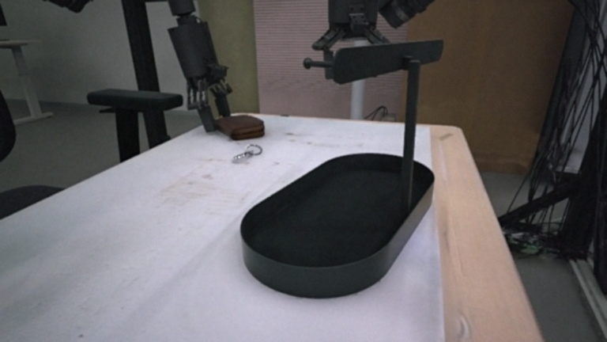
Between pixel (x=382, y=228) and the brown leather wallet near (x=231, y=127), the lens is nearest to pixel (x=382, y=228).
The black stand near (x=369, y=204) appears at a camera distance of 0.44 meters.
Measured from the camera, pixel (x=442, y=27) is 1.92 meters away.
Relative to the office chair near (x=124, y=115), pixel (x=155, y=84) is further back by 1.06 meters.
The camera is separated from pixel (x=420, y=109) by 2.12 meters.
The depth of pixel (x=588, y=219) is 1.29 meters.
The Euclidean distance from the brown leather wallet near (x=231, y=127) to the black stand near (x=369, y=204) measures 0.37 meters.
